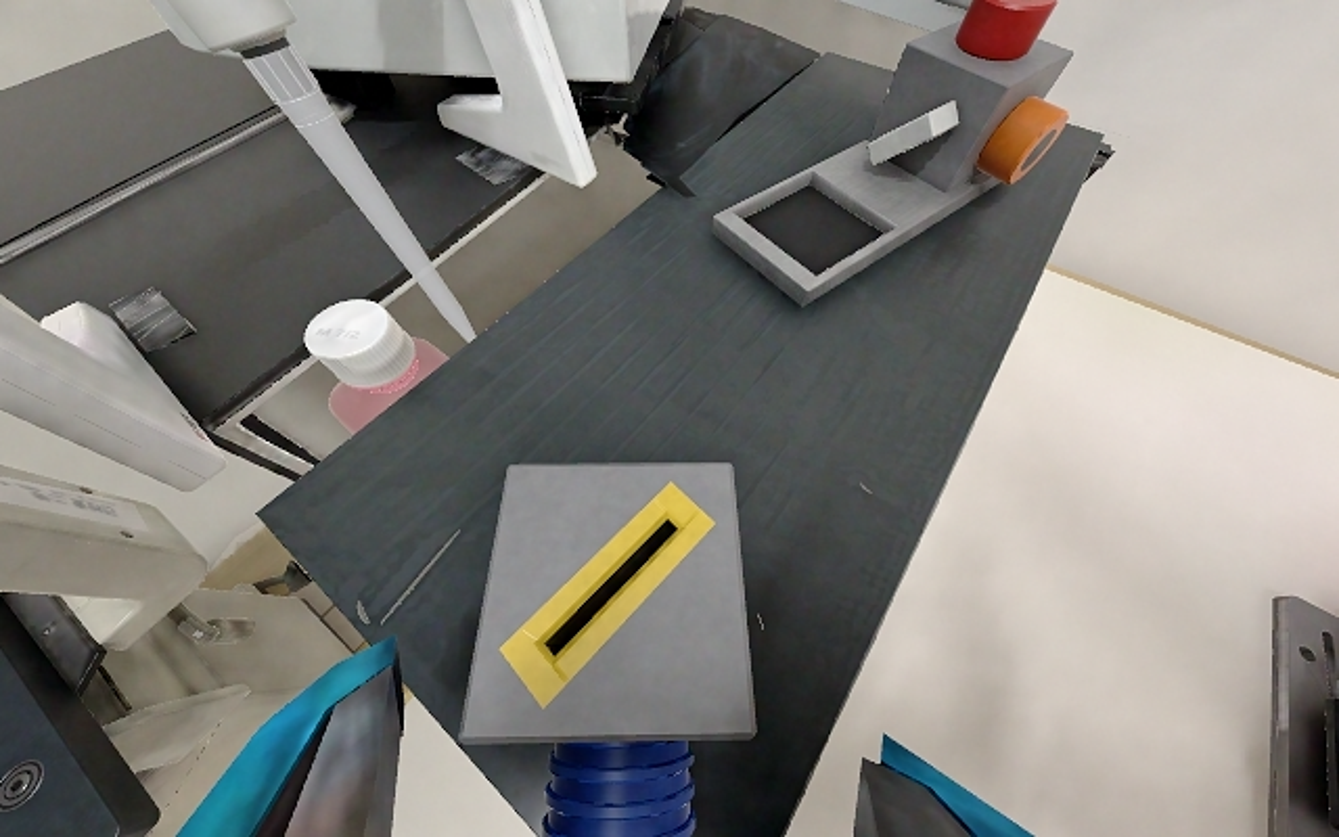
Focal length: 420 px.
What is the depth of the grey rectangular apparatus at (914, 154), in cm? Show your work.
Actual size ≈ 22.0 cm
Opposite edges: (772, 281), (1043, 40)
Apparent size = √((1043 − 772)² + (281 − 40)²) = 363 px
Depth = focal length × actual size ÷ apparent size = 420 × 22.0 ÷ 363 = 25.5 cm
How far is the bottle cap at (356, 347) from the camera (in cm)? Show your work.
Actual size ≈ 3.9 cm
Opposite edges: (332, 372), (388, 316)
Apparent size = √((388 − 332)² + (372 − 316)²) = 79 px
Depth = focal length × actual size ÷ apparent size = 420 × 3.9 ÷ 79 = 20.7 cm
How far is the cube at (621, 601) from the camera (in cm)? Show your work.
Actual size ≈ 6.9 cm
Opposite edges: (483, 604), (744, 600)
Apparent size = √((744 − 483)² + (604 − 600)²) = 261 px
Depth = focal length × actual size ÷ apparent size = 420 × 6.9 ÷ 261 = 11.1 cm
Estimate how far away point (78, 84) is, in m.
0.392
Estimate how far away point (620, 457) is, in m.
0.208
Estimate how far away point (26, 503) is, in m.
0.134
